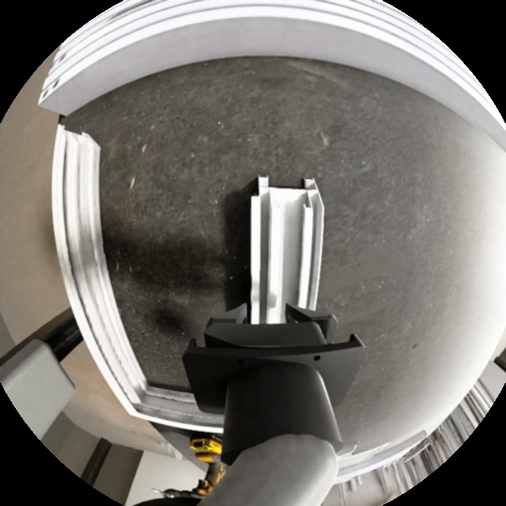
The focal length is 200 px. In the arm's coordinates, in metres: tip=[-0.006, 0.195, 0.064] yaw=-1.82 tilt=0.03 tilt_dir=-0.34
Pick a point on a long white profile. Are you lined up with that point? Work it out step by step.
Long white profile: at (275, 35)
Going straight down, the gripper lands at: (264, 295)
Gap right in the image ≈ 0.014 m
Gap up in the image ≈ 0.322 m
Image right, in the arm's axes = (cos(yaw), sin(yaw)) = (cos(-1.82), sin(-1.82)) = (-0.247, -0.969)
Image up, in the arm's axes = (-sin(yaw), cos(yaw)) = (0.969, -0.247)
Move = gap right · image right + gap up · image up = 0.014 · (-0.247, -0.969) + 0.322 · (0.969, -0.247) = (0.309, -0.093) m
Goal = tip + move = (-0.006, 0.195) + (0.309, -0.093) = (0.303, 0.102) m
Distance to move = √(0.309² + (-0.093)²) = 0.323 m
Lined up (within 0.02 m)? 0.323 ≥ 0.02, so no
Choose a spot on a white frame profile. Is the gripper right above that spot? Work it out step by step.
White frame profile: at (111, 342)
Going straight down, the gripper lands at: (264, 295)
Gap right in the image ≈ -0.243 m
Gap up in the image ≈ -0.097 m
Image right, in the arm's axes = (cos(yaw), sin(yaw)) = (cos(-1.82), sin(-1.82)) = (-0.247, -0.969)
Image up, in the arm's axes = (-sin(yaw), cos(yaw)) = (0.969, -0.247)
Move = gap right · image right + gap up · image up = -0.243 · (-0.247, -0.969) + (-0.097) · (0.969, -0.247) = (-0.034, 0.259) m
Goal = tip + move = (-0.006, 0.195) + (-0.034, 0.259) = (-0.040, 0.454) m
Distance to move = √((-0.034)² + 0.259²) = 0.261 m
Lined up (within 0.02 m)? 0.261 ≥ 0.02, so no
